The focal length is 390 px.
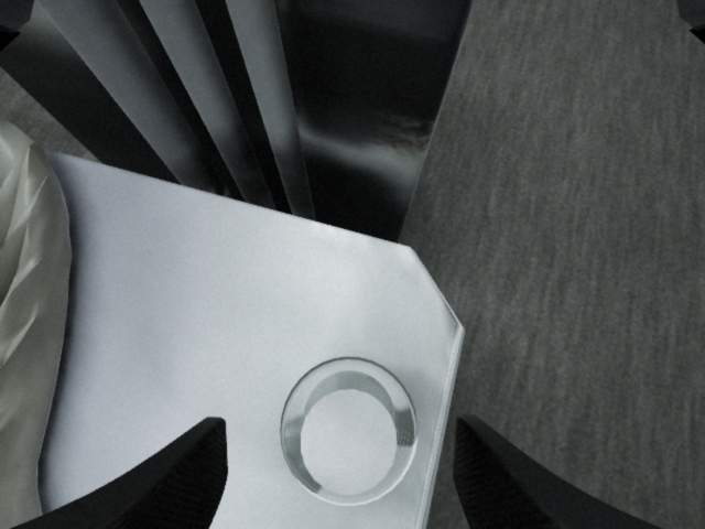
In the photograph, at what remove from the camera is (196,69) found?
0.812 ft

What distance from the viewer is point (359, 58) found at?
0.28 m

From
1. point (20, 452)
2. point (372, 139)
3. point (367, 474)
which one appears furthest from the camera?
point (372, 139)

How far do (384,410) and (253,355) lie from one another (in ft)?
0.59

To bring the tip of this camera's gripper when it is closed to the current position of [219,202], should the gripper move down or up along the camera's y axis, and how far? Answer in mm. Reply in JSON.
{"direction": "up", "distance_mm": 107}

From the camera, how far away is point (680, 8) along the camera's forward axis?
1.2cm

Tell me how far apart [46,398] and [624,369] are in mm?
970

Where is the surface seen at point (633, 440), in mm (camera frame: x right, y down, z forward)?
(563, 351, 781)

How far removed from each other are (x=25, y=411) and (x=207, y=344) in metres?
0.11

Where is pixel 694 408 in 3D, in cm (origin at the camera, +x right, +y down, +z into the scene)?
(70.2, 29.5, 80.2)

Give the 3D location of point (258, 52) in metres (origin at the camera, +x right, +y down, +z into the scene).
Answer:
(-0.052, -0.117, 0.216)

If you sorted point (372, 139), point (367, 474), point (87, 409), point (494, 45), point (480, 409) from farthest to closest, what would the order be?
point (494, 45)
point (480, 409)
point (372, 139)
point (87, 409)
point (367, 474)

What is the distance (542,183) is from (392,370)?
0.86 m

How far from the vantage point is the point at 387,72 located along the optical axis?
27.8 cm

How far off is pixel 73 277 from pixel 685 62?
151.5 cm

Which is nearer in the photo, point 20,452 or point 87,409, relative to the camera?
point 20,452

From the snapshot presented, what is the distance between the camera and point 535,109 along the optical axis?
3.420 feet

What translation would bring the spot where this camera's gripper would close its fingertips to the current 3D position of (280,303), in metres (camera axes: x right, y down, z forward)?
(-0.051, -0.026, 0.173)

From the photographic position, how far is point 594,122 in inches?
40.54

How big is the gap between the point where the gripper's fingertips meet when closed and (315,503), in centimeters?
16.5

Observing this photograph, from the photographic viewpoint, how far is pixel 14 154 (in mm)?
291

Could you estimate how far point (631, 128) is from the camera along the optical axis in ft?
3.36

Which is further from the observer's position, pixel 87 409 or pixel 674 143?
pixel 674 143

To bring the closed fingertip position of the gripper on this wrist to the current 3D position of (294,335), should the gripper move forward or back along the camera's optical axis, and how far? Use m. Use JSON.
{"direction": "forward", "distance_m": 0.166}

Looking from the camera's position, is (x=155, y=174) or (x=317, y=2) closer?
(x=317, y=2)

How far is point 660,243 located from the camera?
92.0 centimetres

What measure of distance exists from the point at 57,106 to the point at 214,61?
1.278ft
